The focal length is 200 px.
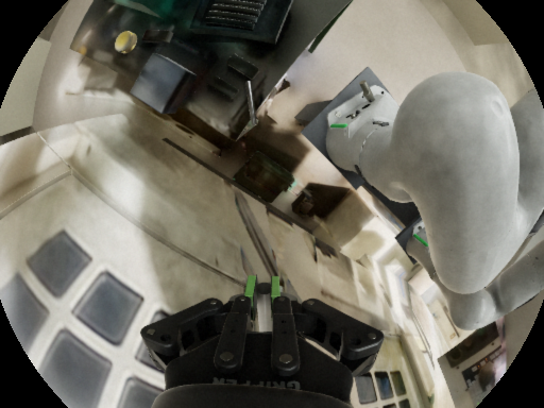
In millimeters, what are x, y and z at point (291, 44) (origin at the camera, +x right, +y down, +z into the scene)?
(47, -382, 366)

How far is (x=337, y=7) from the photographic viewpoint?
30.8cm

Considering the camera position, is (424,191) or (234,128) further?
(234,128)

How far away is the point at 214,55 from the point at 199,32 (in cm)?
8.1

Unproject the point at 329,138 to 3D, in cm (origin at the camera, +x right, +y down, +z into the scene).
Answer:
(12.8, -14.4, 40.9)

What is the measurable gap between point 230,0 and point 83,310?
668 mm

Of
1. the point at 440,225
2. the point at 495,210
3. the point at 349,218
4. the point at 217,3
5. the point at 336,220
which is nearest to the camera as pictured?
the point at 495,210

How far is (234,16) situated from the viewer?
31.4 cm

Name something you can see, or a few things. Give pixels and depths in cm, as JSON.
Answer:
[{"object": "dark block", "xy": [221, 88], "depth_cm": 39.5}, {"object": "dark grey box", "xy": [165, 86], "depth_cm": 34.7}]

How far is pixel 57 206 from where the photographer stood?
0.212 meters

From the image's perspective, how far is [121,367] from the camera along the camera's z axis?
0.136 m

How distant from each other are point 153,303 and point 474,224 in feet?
1.284

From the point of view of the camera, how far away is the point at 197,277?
34.2cm

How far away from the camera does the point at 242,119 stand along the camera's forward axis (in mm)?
453

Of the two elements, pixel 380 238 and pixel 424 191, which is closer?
pixel 424 191

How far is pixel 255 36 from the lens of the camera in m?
0.336

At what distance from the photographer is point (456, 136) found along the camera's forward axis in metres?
0.072

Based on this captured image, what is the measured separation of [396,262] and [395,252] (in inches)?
4.49
